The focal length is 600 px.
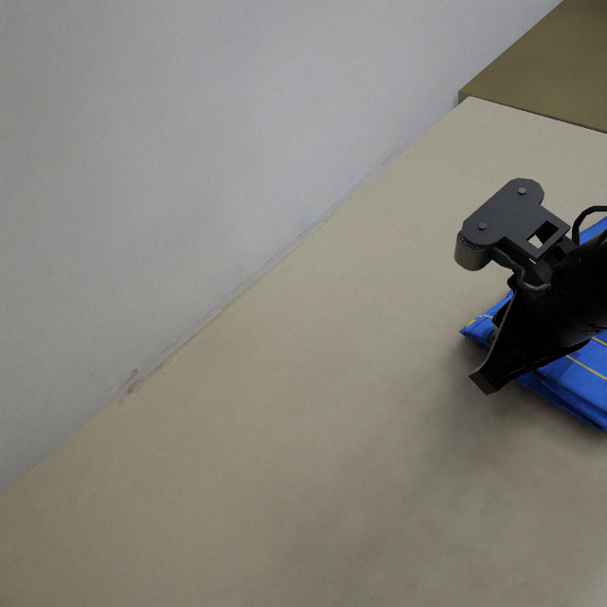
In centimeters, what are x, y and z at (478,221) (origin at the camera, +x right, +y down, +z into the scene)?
(12.4, -5.8, 42.7)

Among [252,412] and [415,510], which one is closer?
[415,510]

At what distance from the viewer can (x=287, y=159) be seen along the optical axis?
69.2cm

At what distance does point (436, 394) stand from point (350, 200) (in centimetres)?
30.7

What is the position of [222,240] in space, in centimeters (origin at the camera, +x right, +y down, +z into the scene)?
(-9.1, -7.1, 67.5)

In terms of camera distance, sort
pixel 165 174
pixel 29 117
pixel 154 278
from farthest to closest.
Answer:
pixel 154 278
pixel 165 174
pixel 29 117

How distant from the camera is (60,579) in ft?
1.73

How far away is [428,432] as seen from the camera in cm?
53.9

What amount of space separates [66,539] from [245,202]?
0.38 m

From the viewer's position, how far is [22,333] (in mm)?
549

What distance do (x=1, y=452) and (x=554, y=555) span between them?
507 millimetres

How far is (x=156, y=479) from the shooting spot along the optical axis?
570mm

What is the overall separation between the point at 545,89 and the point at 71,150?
64.2 centimetres

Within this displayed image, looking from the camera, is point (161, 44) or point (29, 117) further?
point (161, 44)

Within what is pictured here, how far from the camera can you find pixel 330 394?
0.59 metres

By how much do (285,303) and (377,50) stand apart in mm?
325

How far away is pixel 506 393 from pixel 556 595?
0.562 ft

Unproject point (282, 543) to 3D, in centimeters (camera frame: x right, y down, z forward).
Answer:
(-1.8, 20.2, 50.3)

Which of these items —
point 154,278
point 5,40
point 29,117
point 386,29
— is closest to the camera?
point 5,40

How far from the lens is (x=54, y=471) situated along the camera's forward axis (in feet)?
1.97

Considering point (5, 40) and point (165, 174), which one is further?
point (165, 174)

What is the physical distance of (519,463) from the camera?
1.649 feet

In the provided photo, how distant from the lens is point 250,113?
0.62 m
